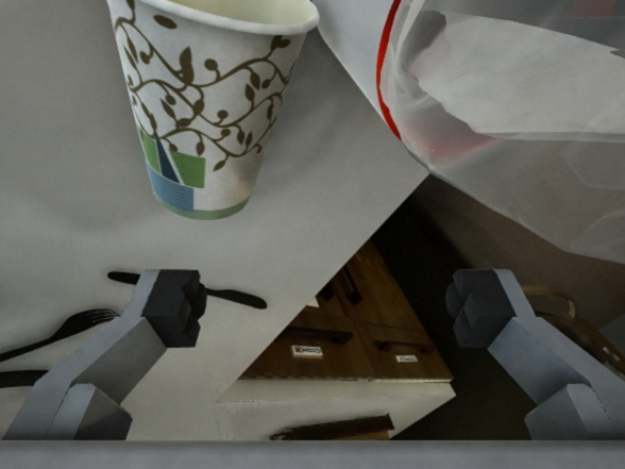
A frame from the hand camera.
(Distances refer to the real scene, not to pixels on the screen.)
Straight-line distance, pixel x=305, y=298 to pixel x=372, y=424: 55 centimeters.
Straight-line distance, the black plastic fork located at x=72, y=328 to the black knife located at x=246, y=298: 15 centimeters.
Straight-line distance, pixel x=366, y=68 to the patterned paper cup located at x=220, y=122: 6 centimeters.
